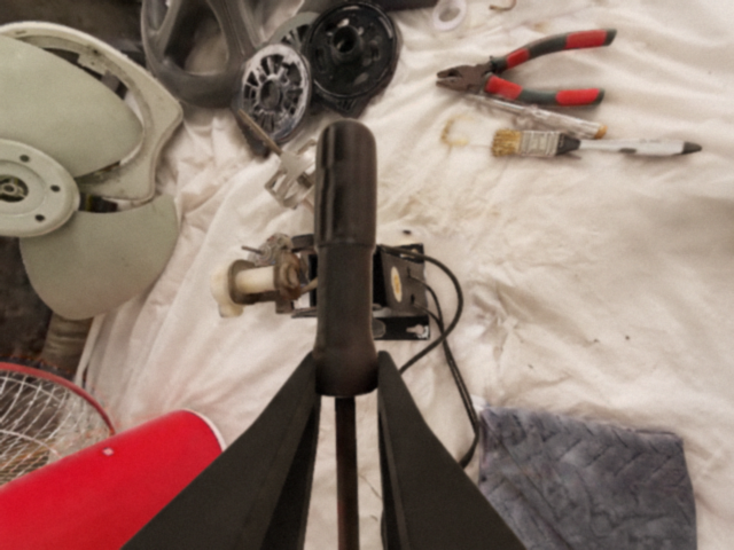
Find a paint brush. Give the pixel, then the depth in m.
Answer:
(524,146), 0.316 m

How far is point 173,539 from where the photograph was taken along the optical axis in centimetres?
3.9

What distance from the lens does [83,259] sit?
43.0 cm

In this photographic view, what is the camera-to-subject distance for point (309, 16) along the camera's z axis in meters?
0.401

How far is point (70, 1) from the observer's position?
0.463 metres

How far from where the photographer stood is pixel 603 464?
0.255 metres

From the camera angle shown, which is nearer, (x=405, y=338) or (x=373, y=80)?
(x=405, y=338)

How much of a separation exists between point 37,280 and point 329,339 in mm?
553

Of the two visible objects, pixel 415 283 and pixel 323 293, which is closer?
pixel 323 293

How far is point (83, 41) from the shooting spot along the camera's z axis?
1.373 ft

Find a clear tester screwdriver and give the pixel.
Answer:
(557,118)

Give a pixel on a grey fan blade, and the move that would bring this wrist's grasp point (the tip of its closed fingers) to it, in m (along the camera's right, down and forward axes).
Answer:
[36, 80], offset (-0.407, -0.271, 0.288)

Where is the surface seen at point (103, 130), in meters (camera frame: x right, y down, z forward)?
(-0.375, -0.207, 0.439)

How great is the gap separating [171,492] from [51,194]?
386 millimetres

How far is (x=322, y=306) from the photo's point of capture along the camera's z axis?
0.291 ft

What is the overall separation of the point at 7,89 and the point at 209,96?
0.220 m

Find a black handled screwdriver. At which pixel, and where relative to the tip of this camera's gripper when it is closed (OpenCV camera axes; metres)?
(354,173), offset (0.002, -0.058, -0.006)

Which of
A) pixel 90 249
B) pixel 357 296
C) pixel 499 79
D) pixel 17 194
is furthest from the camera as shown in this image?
pixel 90 249

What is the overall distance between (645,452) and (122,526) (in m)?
0.472

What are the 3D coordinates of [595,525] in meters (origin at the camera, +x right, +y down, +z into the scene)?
(0.186, 0.204, 0.251)

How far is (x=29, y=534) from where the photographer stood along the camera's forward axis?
0.250 metres

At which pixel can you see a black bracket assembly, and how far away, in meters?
[228, 284], 0.200 meters
